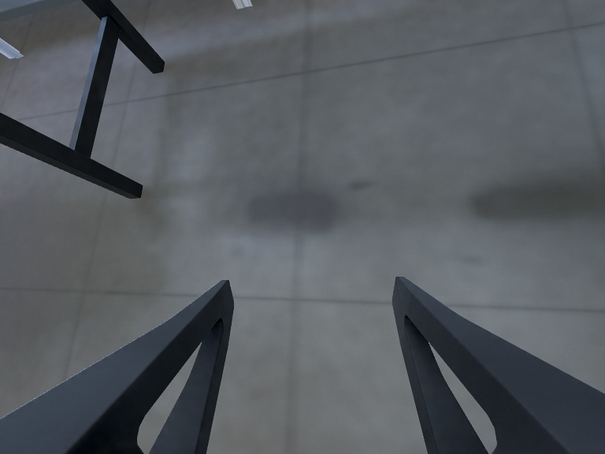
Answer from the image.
### Along the viewing direction, how far away is the spot at <603, 426>?
Options: 14mm | 43mm | 25mm
43mm

### Check whether the spot at <395, 286> lies at a greater depth than the spot at <163, 344>.
Options: No | Yes
Yes

### Please report the distance between the lens and the spot at <466, 340>.
Options: 66mm | 96mm | 140mm
66mm

